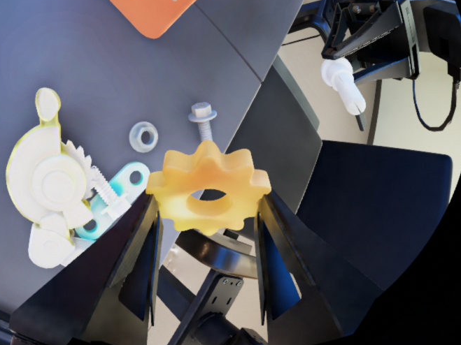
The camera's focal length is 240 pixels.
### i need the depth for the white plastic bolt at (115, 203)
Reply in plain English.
About 202 millimetres.

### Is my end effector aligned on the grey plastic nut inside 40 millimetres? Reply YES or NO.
NO

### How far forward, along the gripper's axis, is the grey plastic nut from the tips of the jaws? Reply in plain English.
Estimated 125 millimetres.

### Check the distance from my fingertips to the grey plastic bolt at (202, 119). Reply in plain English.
Around 161 millimetres, I'd say.

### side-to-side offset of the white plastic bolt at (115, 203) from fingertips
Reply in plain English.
80 millimetres left.

